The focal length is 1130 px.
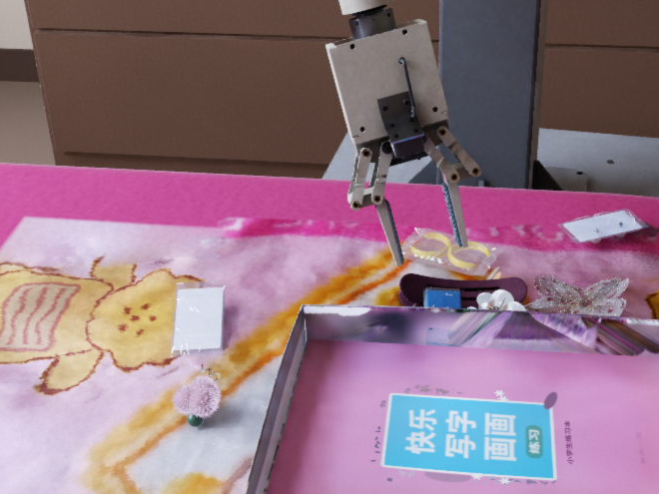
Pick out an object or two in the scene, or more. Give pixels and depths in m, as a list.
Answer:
- white card (203, 335): 0.967 m
- yellow hoop earrings (418, 247): 1.074 m
- stud earrings (616, 223): 1.088 m
- pink pompom (189, 400): 0.869 m

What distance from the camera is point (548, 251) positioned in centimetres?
108.7

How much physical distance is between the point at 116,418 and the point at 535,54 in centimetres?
71.7

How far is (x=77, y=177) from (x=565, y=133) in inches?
32.22

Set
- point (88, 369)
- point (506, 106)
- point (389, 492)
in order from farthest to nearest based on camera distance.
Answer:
point (506, 106) > point (88, 369) > point (389, 492)

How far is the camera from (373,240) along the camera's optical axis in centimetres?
111.2

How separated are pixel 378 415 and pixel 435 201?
0.354 meters

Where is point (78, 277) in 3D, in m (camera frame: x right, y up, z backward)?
(-0.238, -0.029, -1.071)

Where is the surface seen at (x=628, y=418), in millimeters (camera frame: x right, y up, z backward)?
(229, -132, -860)

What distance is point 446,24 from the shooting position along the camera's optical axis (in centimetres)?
135.6

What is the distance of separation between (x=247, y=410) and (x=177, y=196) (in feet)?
1.202

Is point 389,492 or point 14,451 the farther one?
point 14,451

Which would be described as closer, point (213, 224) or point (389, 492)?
point (389, 492)

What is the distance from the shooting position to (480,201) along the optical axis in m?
1.166

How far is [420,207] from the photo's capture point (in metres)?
1.163

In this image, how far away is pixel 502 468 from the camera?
82.0cm

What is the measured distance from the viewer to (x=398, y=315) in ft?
3.096

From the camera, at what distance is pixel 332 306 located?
3.102ft
